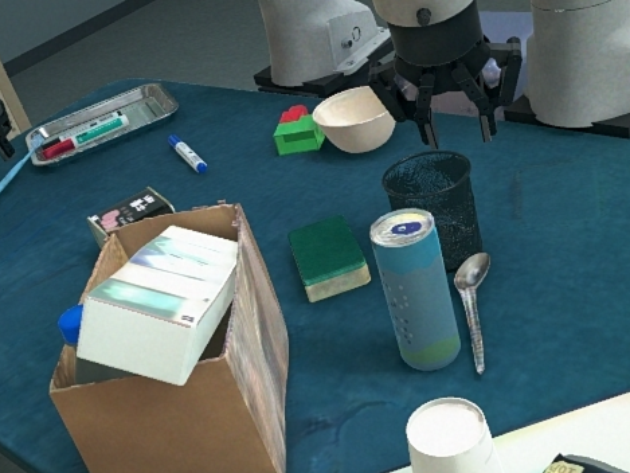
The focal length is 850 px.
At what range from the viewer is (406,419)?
703 mm

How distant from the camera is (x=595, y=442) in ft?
2.053

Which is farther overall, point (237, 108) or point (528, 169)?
point (237, 108)

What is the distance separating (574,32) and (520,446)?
1.736 feet

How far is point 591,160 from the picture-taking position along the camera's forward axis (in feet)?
3.171

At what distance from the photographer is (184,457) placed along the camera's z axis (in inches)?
25.29

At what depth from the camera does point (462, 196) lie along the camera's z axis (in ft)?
2.704

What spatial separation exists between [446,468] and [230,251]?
28.8cm

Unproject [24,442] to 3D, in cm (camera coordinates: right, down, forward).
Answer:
(-27.7, 19.7, 80.4)

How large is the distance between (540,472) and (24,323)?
0.629 m

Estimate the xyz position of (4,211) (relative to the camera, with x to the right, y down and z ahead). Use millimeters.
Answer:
(-466, -37, 1268)

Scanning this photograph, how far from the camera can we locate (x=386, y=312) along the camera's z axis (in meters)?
0.830

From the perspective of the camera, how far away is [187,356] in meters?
0.540

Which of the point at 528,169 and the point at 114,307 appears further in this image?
the point at 528,169

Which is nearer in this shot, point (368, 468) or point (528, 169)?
point (368, 468)

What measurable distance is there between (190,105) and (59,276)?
0.479 metres

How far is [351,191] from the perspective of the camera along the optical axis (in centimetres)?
104.9
